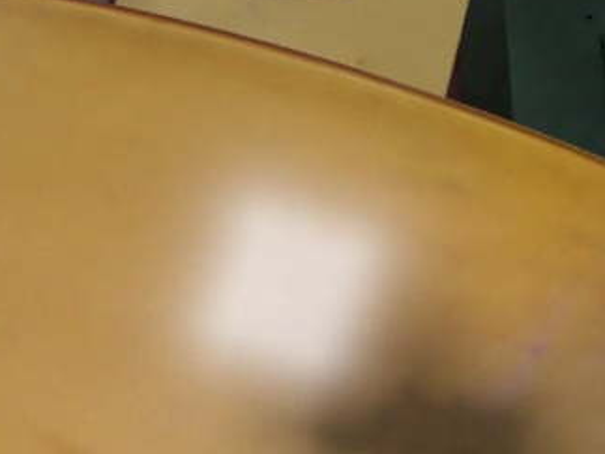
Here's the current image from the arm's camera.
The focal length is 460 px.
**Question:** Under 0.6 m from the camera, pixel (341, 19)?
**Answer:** Yes

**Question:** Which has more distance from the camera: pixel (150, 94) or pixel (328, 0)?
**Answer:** Pixel (328, 0)

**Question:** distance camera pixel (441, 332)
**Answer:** 0.175 m

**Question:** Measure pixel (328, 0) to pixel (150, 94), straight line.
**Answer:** 0.351 m

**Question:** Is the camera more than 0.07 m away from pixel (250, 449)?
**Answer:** Yes

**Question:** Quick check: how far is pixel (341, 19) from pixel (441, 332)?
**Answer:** 0.394 m

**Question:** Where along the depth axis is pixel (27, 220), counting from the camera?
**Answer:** 0.188 m

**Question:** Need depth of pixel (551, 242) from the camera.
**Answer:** 0.174 m

